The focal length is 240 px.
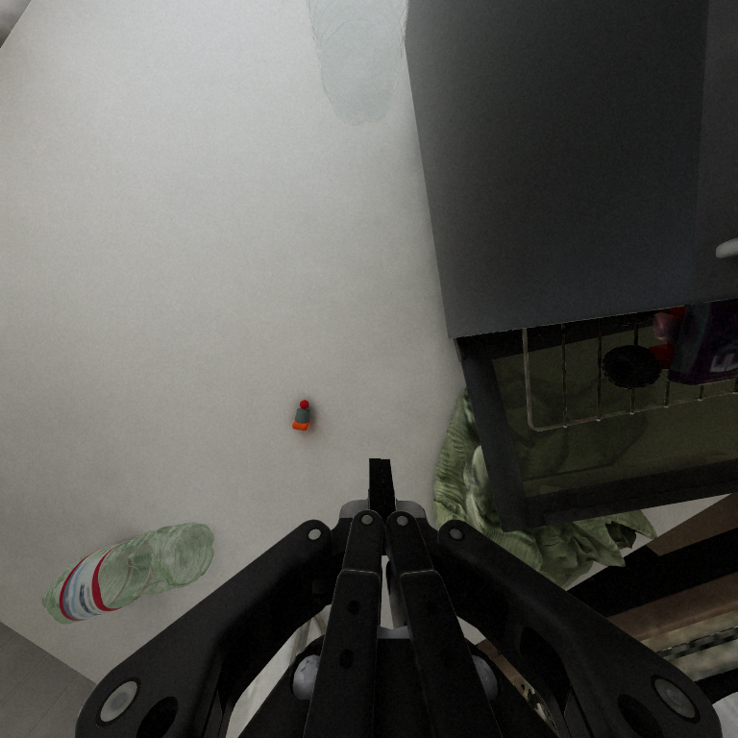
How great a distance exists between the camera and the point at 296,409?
0.858 ft

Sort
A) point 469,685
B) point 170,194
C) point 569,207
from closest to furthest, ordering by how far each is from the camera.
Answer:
1. point 469,685
2. point 569,207
3. point 170,194

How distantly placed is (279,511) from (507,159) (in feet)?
1.18

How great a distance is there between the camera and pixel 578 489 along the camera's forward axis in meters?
0.20

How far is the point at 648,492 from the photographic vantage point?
19.9cm

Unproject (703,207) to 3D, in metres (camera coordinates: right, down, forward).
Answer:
(0.062, -0.030, 0.045)

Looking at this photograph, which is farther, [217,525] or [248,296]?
[217,525]

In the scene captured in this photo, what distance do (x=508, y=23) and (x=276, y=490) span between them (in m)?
0.36

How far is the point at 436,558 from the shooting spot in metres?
0.08

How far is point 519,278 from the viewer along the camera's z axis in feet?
0.33

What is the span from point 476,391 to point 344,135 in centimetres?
25.2

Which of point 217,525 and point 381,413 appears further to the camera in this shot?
point 217,525

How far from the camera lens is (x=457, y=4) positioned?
0.10 meters

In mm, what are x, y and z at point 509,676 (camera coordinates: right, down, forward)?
(205, 449, 349)

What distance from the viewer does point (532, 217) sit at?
8.6 centimetres

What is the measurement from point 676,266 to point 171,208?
1.068 ft

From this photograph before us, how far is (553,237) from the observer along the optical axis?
80 millimetres
